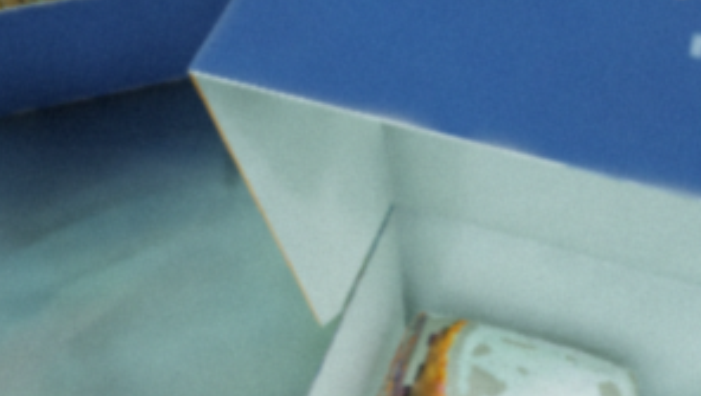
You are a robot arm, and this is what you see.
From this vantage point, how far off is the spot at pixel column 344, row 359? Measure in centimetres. 19.4
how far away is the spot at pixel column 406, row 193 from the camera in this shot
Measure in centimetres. 20.3
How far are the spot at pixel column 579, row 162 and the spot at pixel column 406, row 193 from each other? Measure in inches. 4.9
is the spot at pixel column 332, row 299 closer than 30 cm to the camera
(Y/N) Y
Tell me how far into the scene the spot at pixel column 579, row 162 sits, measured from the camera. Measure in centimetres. 7.9
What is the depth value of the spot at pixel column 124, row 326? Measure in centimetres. 24.6
